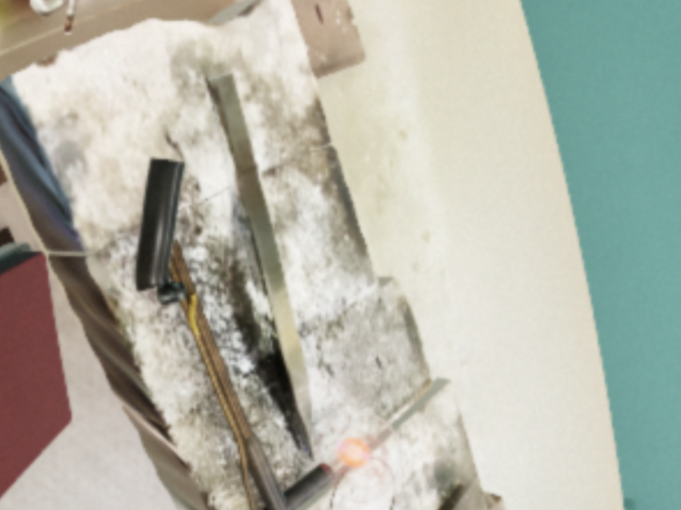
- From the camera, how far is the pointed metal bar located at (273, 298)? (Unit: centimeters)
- 40.0 centimeters.
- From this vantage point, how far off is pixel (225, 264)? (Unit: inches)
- 15.2 inches.
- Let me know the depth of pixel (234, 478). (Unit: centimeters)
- 39.7 centimeters.
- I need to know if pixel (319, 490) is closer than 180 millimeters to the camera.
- No.
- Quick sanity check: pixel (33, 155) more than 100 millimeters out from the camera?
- Yes.
